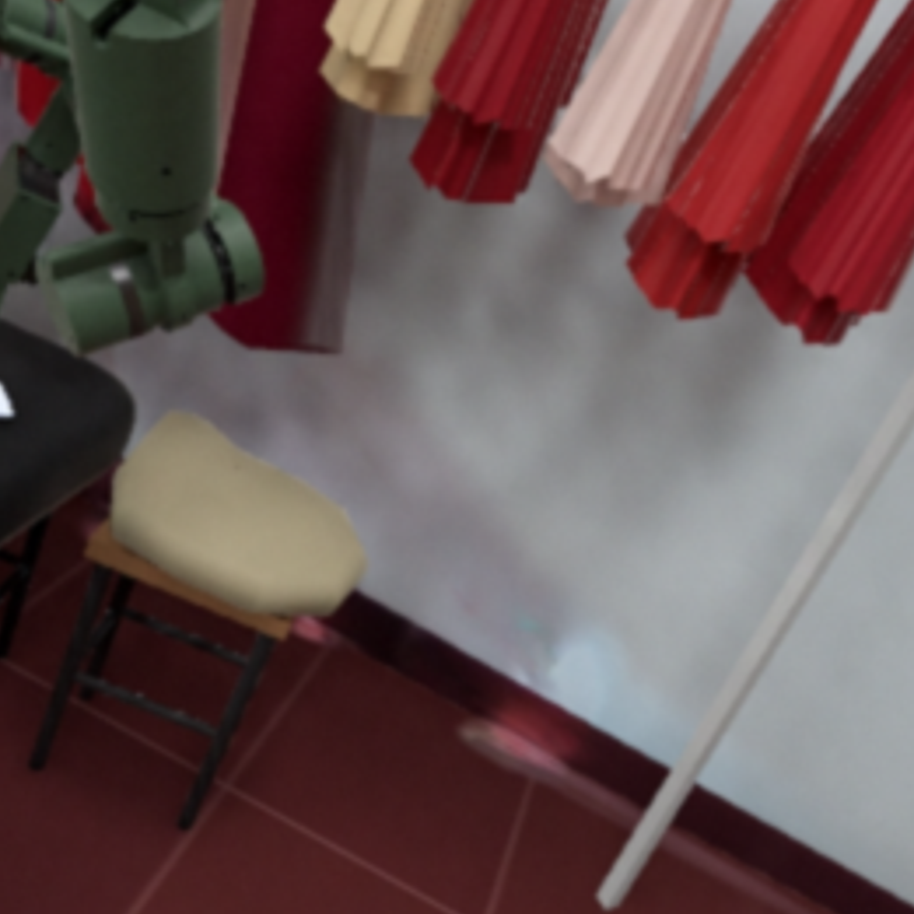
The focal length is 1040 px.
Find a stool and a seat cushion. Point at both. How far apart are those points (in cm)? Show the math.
Stool: pixel (120, 562), depth ≈ 115.3 cm
Seat cushion: pixel (229, 534), depth ≈ 114.1 cm
Offset in the image plane ≈ 12.8 cm
Depth offset = 115.3 − 114.1 = 1.2 cm
Straight-line distance = √(offset in the image plane² + depth offset²) = √(12.8² + 1.2²) = 12.9 cm
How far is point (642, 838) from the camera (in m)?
1.48
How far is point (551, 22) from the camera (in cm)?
98.4
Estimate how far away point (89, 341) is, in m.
0.67
